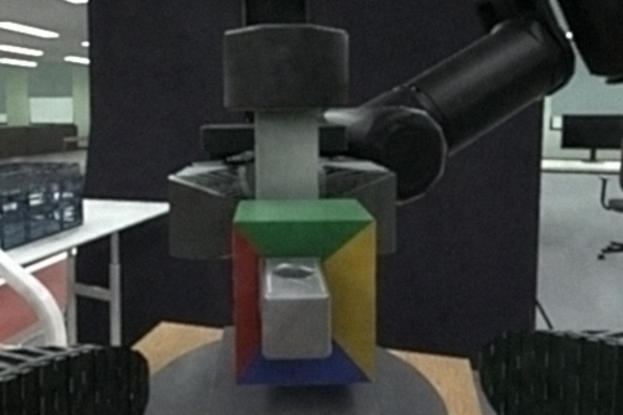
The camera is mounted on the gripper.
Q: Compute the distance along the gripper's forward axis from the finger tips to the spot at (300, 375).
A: 17 mm
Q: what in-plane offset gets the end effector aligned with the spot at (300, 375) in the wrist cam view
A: 0 mm left, 17 mm down
